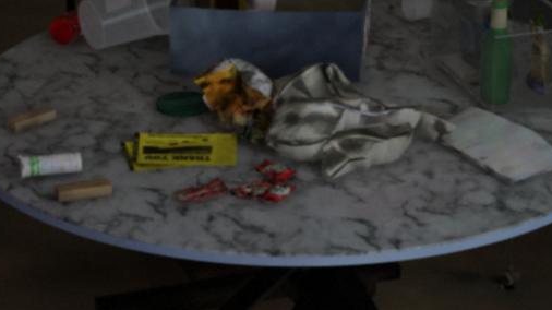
The clear plastic container @ (116,6) and the red wrapped sweet @ (274,168): distance (meters)? No need to be exact.
Answer:
0.6 m
Give me the direct distance from the green oval disc @ (175,105) to the yellow cards @ (226,153). Answer in meters. No need to be exact.
Answer:
0.2 m
Is the striped cloth @ (369,136) more distant from the camera than 4.2 m? Reply YES or NO.
Answer:
NO
camera to the yellow cards @ (226,153) distance pls
Answer in meters. No need to be exact.
Answer:
2.7 m
Need depth of the surface at (542,177) from the camera. Answer in meters. No need to be exact.
Answer:
2.6 m
How far away from the viewer does the snack bag @ (242,107) sit (meters)? No need to be exact.
Answer:
2.8 m
